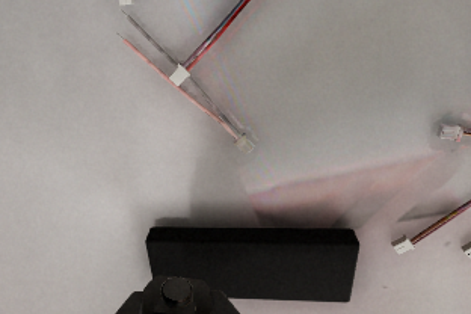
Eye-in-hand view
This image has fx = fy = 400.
The separation between the fingertips and the flat black block seen at (335, 251) measures 53 mm.
